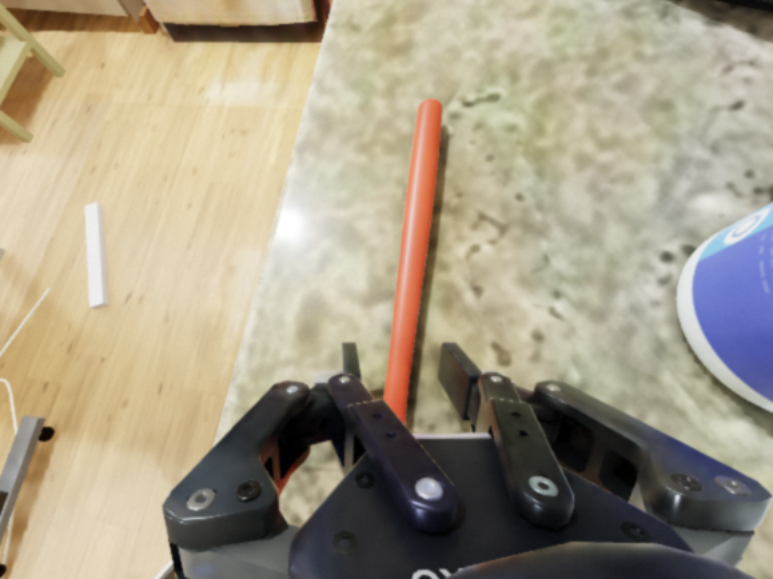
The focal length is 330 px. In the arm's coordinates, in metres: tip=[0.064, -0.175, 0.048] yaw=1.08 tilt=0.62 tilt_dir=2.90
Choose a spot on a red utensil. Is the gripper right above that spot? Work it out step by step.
Red utensil: at (405, 319)
Spot straight below the gripper: (396, 359)
Error right in the image ~ 0.006 m
Error up in the image ~ 0.021 m
Image right, in the arm's axes = (cos(yaw), sin(yaw)) = (cos(1.08), sin(1.08)) = (0.471, 0.882)
Image up, in the arm's axes = (-sin(yaw), cos(yaw)) = (-0.882, 0.471)
Move = error right * image right + error up * image up = 0.006 * (0.471, 0.882) + 0.021 * (-0.882, 0.471) = (-0.016, 0.015) m
Goal = tip + move = (0.064, -0.175) + (-0.016, 0.015) = (0.048, -0.160) m
Distance to move = sqrt((-0.016)**2 + 0.015**2) = 0.022 m
Lined up (within 0.02 m)? 0.022 >= 0.02, so no
